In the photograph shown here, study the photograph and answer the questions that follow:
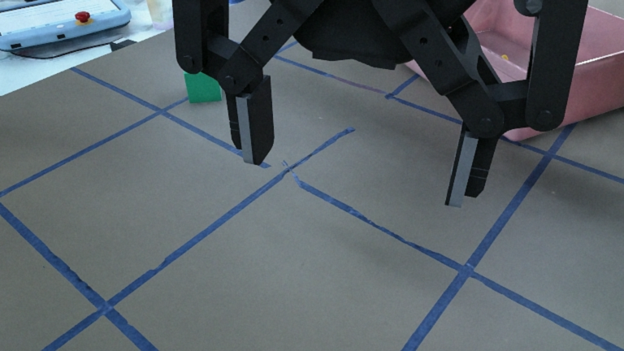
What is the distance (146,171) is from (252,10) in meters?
0.547

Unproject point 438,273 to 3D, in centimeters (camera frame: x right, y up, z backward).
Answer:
(12.2, -9.5, -46.9)

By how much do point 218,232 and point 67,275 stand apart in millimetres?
151

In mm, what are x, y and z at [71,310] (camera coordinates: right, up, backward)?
(-220, -123, -444)

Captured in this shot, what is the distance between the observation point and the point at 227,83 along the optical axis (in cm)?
19.8

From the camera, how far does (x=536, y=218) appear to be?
52.6cm

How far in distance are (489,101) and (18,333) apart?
17.40 inches

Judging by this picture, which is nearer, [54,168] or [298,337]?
[298,337]

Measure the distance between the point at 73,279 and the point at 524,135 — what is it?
55.0cm

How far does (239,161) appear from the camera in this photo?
2.017 feet

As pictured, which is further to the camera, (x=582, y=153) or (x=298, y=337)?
(x=582, y=153)

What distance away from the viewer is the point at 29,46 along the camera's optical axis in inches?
41.33

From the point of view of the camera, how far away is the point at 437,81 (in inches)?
6.46

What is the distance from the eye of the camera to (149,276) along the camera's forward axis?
1.551ft

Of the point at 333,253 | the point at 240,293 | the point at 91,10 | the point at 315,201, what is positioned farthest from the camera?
the point at 91,10

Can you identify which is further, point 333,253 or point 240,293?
point 333,253

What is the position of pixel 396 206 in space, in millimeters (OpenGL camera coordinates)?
(95, -35, -544)

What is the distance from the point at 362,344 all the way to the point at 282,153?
286 mm

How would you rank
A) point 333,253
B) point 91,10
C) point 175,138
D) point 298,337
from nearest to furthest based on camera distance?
1. point 298,337
2. point 333,253
3. point 175,138
4. point 91,10

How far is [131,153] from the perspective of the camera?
2.076ft

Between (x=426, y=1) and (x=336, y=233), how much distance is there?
1.236ft

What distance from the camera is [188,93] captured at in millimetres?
717

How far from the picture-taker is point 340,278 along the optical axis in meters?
0.467
